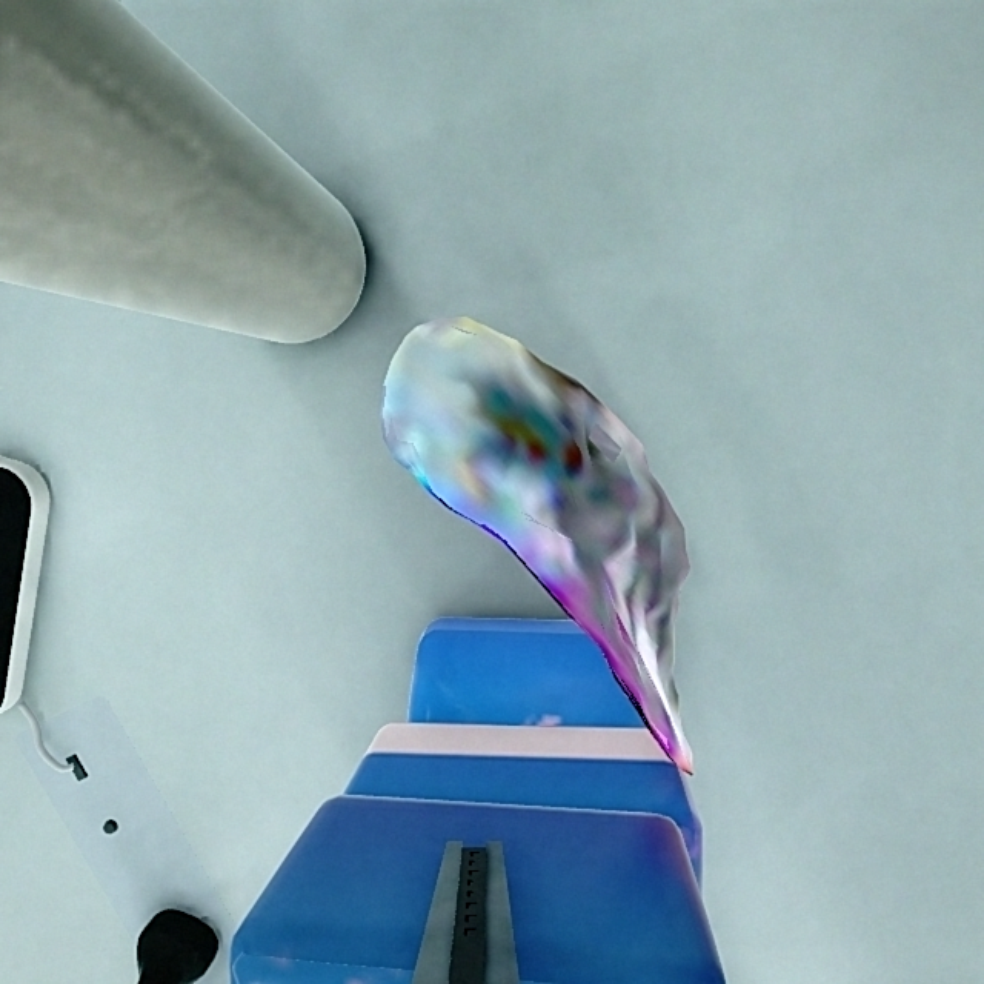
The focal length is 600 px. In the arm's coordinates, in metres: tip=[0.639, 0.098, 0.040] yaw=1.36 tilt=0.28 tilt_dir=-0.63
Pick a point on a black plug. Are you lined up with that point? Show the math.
Black plug: at (171, 932)
Spot straight below the gripper: (509, 685)
Gap right in the picture ≈ -0.166 m
Gap up in the picture ≈ -0.148 m
Picture right, in the arm's axes = (cos(yaw), sin(yaw)) = (cos(1.36), sin(1.36)) = (0.209, 0.978)
Picture up, in the arm's axes = (-sin(yaw), cos(yaw)) = (-0.978, 0.209)
Move = gap right × picture right + gap up × picture up = -0.166 × (0.209, 0.978) + (-0.148) × (-0.978, 0.209) = (0.110, -0.193) m
New position = tip + move = (0.639, 0.098) + (0.110, -0.193) = (0.749, -0.095) m
Distance to move = √(0.110² + (-0.193)²) = 0.222 m
Lined up (within 0.02 m)? 0.222 ≥ 0.02, so no
